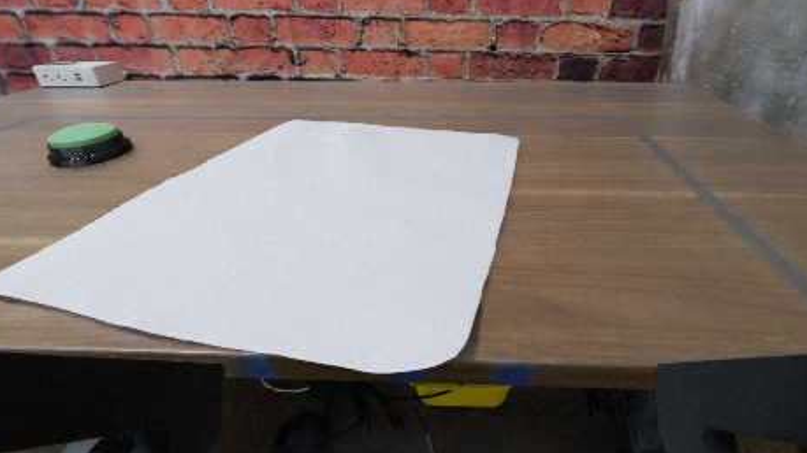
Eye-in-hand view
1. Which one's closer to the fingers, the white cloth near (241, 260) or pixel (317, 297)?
pixel (317, 297)
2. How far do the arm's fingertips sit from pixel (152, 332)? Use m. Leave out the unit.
0.278
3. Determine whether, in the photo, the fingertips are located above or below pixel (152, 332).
below
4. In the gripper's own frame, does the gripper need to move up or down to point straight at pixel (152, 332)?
down
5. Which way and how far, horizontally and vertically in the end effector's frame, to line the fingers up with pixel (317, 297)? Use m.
left 0.105; down 0.023
